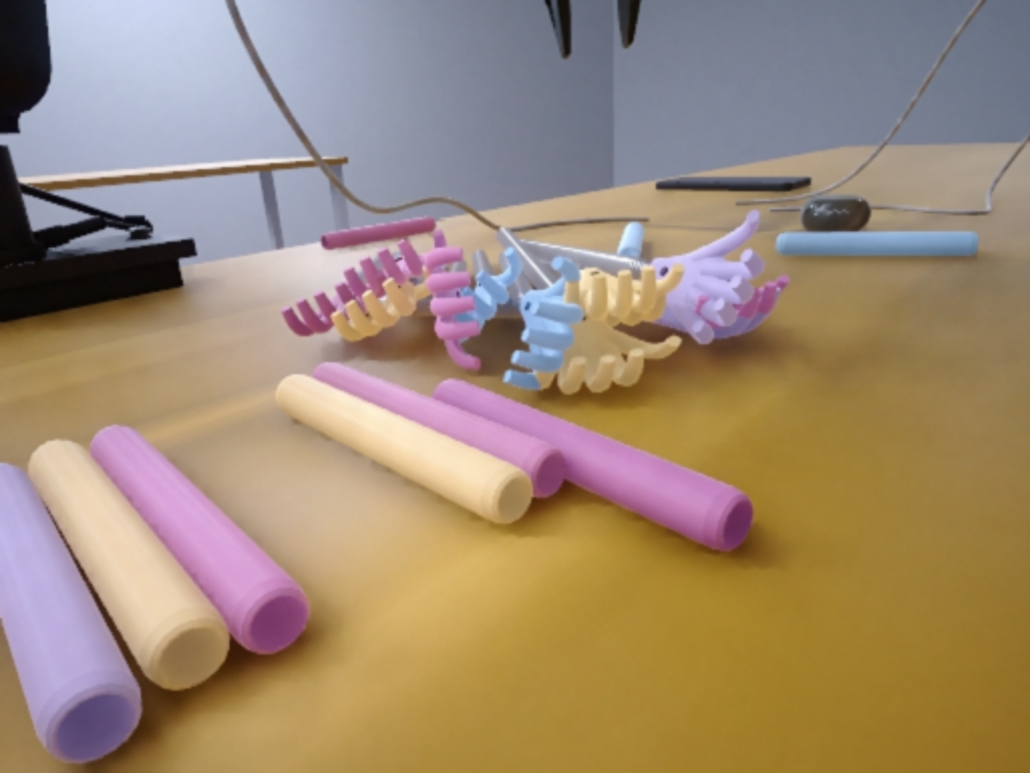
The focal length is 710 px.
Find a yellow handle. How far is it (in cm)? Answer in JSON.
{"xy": [306, 397], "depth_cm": 20.5}
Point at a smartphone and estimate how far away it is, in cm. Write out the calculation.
Pixel: (773, 184)
Opposite edges: (655, 184), (810, 184)
Size in pixels = 810 − 655 = 155 px
Real size ≈ 16.8 cm
Distance from the camera = focal length × real size / size in pixels = 710 × 16.8 / 155 = 77.0 cm
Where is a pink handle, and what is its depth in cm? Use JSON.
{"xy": [654, 478], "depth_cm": 14.7}
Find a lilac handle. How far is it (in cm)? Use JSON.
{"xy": [87, 705], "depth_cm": 10.9}
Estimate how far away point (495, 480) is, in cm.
15.0
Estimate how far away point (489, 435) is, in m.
0.17
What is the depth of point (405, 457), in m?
0.17
